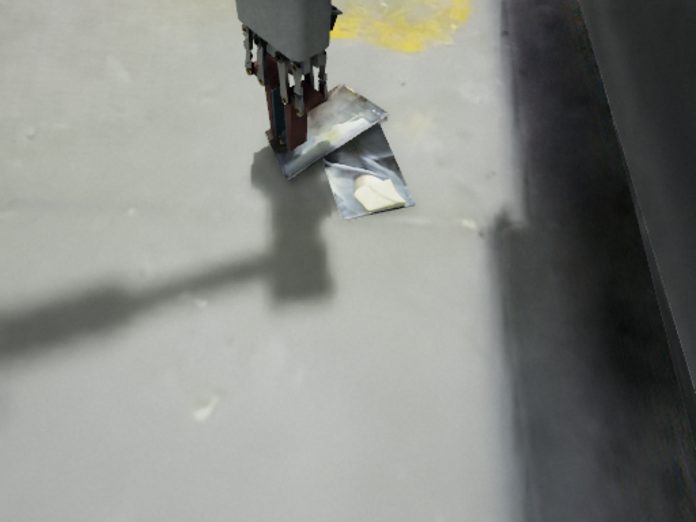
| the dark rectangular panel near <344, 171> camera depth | 0.660 m |
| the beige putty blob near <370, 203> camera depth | 0.629 m |
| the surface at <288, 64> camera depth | 0.556 m |
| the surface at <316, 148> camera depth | 0.672 m |
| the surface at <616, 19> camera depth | 0.322 m |
